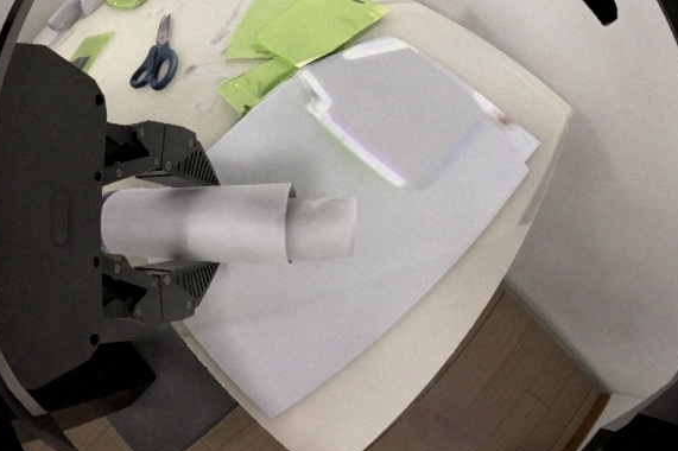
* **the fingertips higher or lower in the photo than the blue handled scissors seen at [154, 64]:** lower
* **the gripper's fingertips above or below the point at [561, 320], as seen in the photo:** above
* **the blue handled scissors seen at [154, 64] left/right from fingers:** left 16.4 centimetres
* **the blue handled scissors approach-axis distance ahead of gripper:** 13.4 centimetres
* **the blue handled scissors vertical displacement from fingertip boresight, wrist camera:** up 23.3 centimetres
